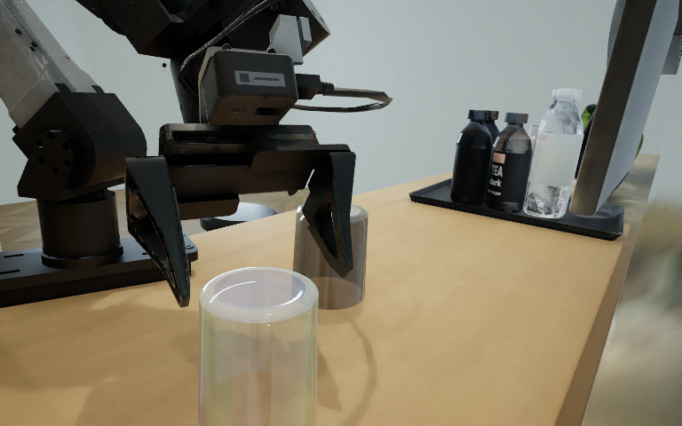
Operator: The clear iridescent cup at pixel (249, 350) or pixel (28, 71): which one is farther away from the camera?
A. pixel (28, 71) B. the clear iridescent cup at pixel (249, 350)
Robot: A
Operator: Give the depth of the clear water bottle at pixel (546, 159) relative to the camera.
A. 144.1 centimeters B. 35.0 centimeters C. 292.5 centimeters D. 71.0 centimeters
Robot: D
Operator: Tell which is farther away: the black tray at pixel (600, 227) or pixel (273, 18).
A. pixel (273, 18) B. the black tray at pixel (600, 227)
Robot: B
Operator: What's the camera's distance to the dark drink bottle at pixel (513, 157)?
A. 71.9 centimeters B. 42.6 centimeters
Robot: A
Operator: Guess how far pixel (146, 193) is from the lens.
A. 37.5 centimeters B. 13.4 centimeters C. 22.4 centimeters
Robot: C
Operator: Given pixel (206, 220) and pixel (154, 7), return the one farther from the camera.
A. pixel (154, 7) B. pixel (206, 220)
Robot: B
